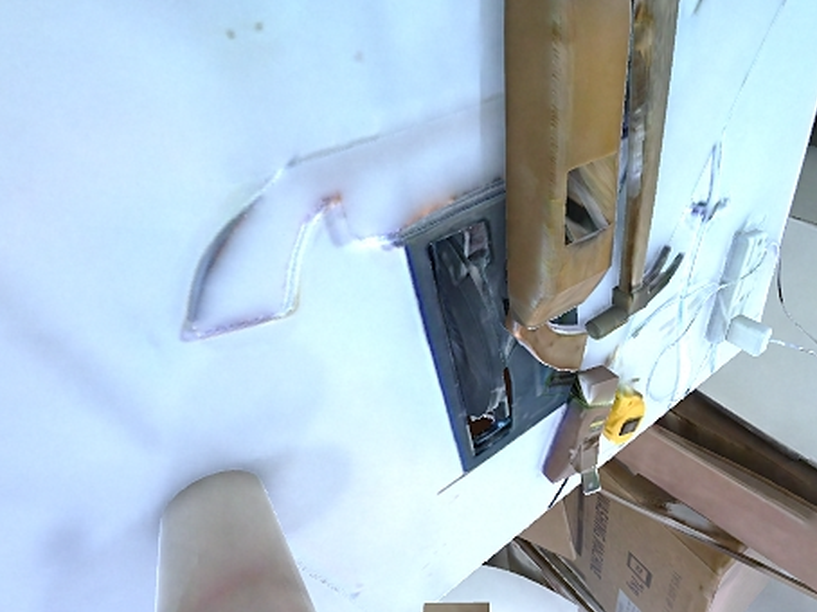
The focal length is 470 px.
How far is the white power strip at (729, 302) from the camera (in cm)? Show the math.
Physical size ~ 15.0 cm
Edges: (715, 345), (753, 230)
Apparent size = sqrt((753 - 715)**2 + (345 - 230)**2) = 121 px
Distance = focal length * physical size / apparent size = 470 * 15.0 / 121 = 58.3 cm
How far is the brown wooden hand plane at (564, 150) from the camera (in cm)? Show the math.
Physical size ~ 6.9 cm
Edges: (505, 150), (620, 150)
Apparent size = 620 - 505 = 115 px
Distance = focal length * physical size / apparent size = 470 * 6.9 / 115 = 28.2 cm
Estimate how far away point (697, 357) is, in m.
0.62
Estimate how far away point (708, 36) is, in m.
0.37
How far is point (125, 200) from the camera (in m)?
0.20
